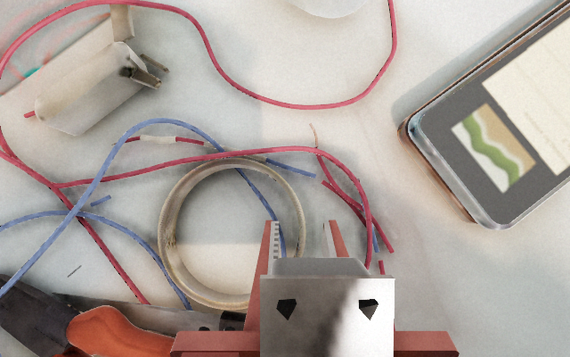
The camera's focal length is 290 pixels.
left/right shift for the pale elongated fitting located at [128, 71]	4 inches to the left
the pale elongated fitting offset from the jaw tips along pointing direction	2 inches
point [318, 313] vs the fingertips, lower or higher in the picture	lower
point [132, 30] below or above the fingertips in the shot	above
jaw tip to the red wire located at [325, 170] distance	2 inches
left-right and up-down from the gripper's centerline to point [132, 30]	4 inches to the left / 4 inches up
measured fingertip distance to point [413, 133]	4 inches
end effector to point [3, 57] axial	2 inches
